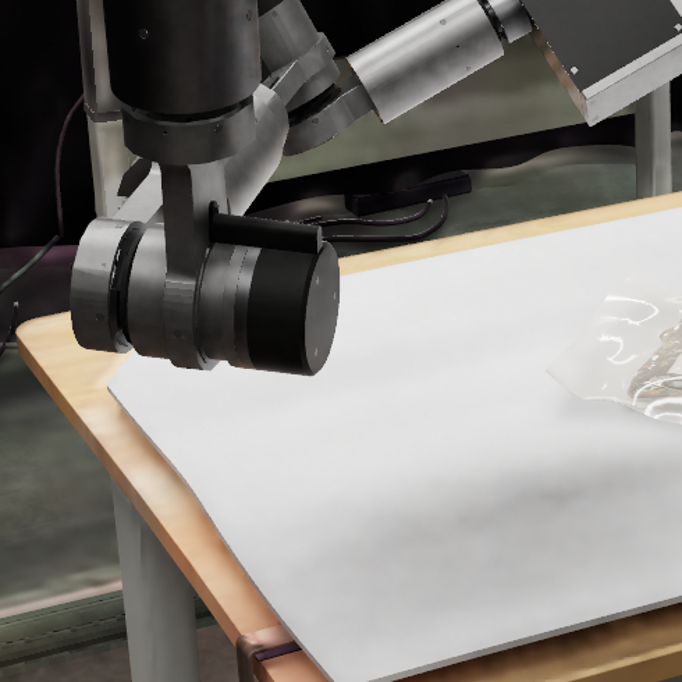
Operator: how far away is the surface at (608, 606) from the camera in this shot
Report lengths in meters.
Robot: 1.25 m.
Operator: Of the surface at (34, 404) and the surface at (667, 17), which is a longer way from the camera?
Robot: The surface at (34, 404).
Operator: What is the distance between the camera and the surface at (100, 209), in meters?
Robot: 3.00 m.
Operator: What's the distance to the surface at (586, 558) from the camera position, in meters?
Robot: 1.30 m.
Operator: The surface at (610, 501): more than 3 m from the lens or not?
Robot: No.
